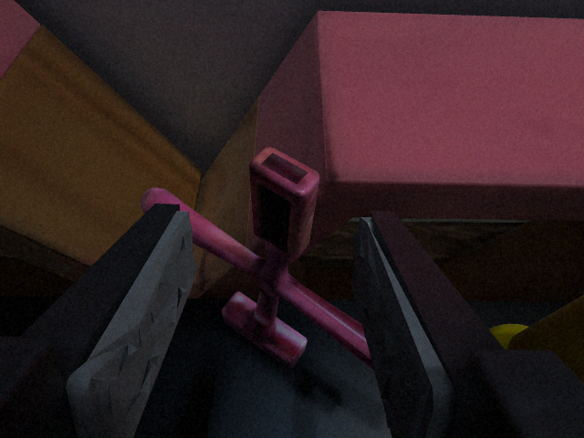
Report the horizontal and vertical correction that brings the gripper in line with the point at (304, 8). I need it in cm. Round it.
=> right 1 centimetre and up 5 centimetres
Does the point at (74, 7) appear on the left or right relative to the tool tip?
=> left
how much do we translate the arm in the plane normal to the approach direction to target the point at (45, 259)
I need it in cm. Round it.
=> left 9 centimetres and down 4 centimetres
Does the TCP fall short of the point at (45, 259) after 3 centimetres along its heading? (Y/N)
=> Y
Distance from the jaw tips to the point at (304, 8) along the approach axis (cm)? Round it.
=> 14 centimetres
How far forward along the gripper's axis does the point at (74, 7) sit relative to the gripper's fingertips (cm)? Round it.
=> 14 centimetres
wrist camera vertical offset from the tool axis to the point at (74, 7)
I need it in cm. Round it.
=> up 5 centimetres
